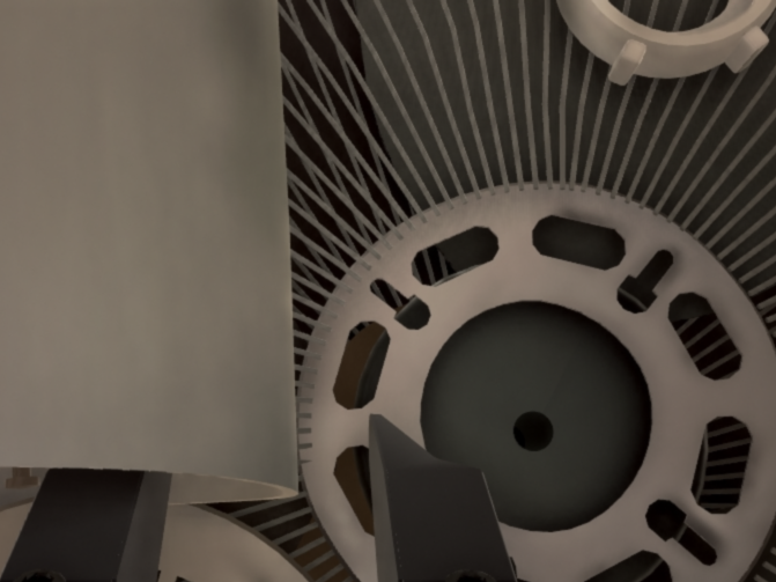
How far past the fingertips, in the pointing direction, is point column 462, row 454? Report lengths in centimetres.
3.9 cm
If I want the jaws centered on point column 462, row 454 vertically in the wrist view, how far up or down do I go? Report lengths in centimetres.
down: 2.1 cm
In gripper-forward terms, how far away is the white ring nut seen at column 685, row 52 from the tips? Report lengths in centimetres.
5.6 cm
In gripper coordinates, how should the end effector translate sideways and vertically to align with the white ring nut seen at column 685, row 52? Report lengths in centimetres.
right: 7.8 cm, then up: 5.5 cm
